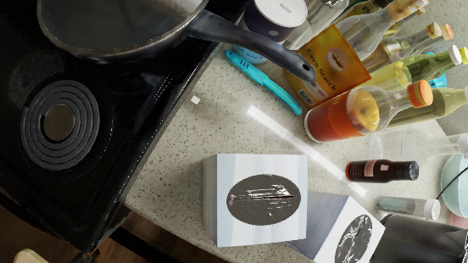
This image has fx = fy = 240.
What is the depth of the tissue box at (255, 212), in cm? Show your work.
Real size ≈ 10.9 cm
Opposite edges: (255, 154), (255, 244)
Apparent size = 244 - 154 = 90 px
Distance from the camera = focal length * real size / apparent size = 240 * 10.9 / 90 = 29.1 cm
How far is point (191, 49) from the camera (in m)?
0.357
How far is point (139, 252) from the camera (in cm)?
107.2
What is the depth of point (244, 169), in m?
0.282
